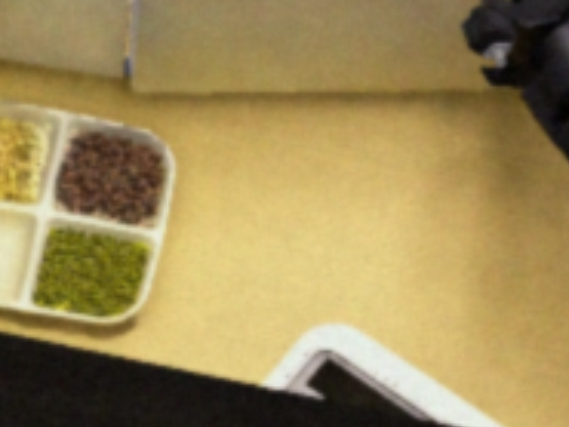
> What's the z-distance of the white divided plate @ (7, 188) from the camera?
431 centimeters
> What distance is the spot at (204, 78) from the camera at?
432 centimeters
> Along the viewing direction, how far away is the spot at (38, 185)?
432 centimeters
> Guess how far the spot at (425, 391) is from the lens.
410 centimeters
